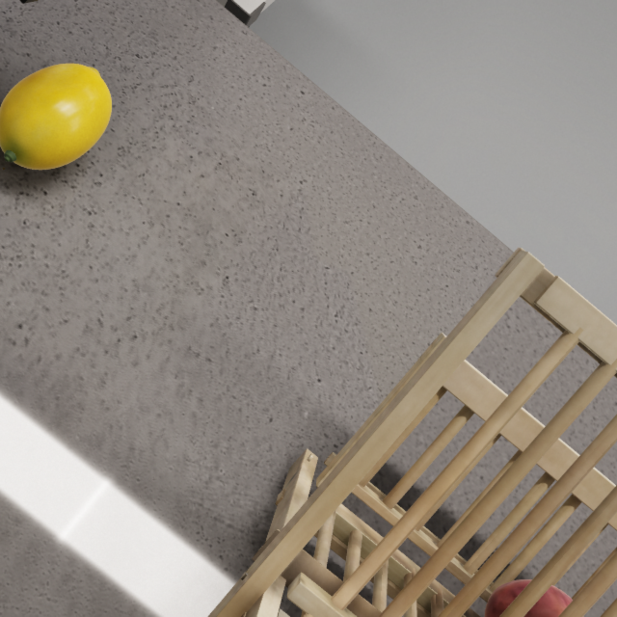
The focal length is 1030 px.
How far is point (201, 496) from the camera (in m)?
0.64
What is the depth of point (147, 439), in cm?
64.4
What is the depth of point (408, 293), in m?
0.78
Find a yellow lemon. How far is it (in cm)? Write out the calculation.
Pixel: (43, 121)
Opposite edges: (37, 70), (70, 162)
Apparent size = √((70 − 37)² + (162 − 70)²) = 98 px
Physical size ≈ 6.4 cm
Distance from the camera = focal length × physical size / apparent size = 1030 × 6.4 / 98 = 67.3 cm
